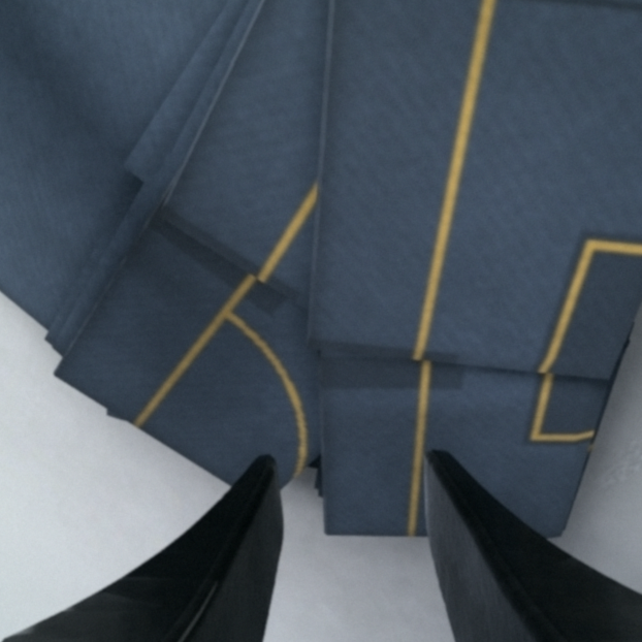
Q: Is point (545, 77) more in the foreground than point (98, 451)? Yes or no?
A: yes
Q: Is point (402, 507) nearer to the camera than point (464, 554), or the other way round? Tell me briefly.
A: Looks like point (464, 554).
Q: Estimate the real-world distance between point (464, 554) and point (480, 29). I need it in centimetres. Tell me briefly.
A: 9.9 centimetres
